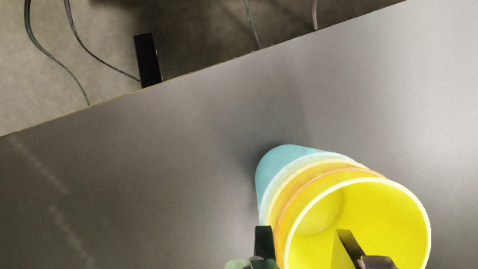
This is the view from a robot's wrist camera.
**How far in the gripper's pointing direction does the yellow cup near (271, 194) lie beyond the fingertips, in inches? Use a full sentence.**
The forward distance from the fingertips along the gripper's pointing direction to the yellow cup near (271, 194) is 2.2 in.

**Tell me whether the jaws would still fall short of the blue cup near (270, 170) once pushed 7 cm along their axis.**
yes

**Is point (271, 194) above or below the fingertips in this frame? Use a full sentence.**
In the frame, point (271, 194) is above the fingertips.

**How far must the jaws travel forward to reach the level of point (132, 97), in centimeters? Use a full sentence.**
Measured along the approach axis, the fingertips are short of point (132, 97) by 13.6 cm.

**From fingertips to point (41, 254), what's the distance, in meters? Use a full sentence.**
Distance from the claw tips to point (41, 254) is estimated at 0.236 m.

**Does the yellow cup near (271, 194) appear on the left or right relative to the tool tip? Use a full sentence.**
For alignment with the yellow cup near (271, 194), the direction of travel is left.

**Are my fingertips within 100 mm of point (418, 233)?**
yes

